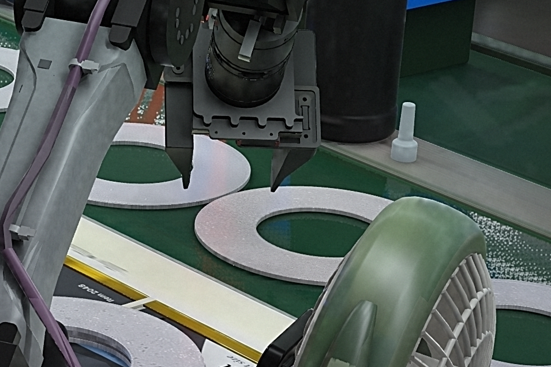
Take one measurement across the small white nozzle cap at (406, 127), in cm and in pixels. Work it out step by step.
True size ≈ 5.2 cm
Opposite edges: (402, 162), (409, 102)
Size in pixels = √((409 − 402)² + (162 − 102)²) = 60 px
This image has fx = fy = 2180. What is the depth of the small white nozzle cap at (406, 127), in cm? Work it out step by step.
Distance from the camera = focal length × true size ÷ size in pixels = 2180 × 5.2 ÷ 60 = 188.9 cm
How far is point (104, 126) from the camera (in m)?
1.175
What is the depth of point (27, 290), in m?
1.100
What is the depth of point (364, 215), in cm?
174.7
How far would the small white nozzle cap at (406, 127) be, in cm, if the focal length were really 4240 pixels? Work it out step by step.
Distance from the camera = focal length × true size ÷ size in pixels = 4240 × 5.2 ÷ 60 = 367.5 cm
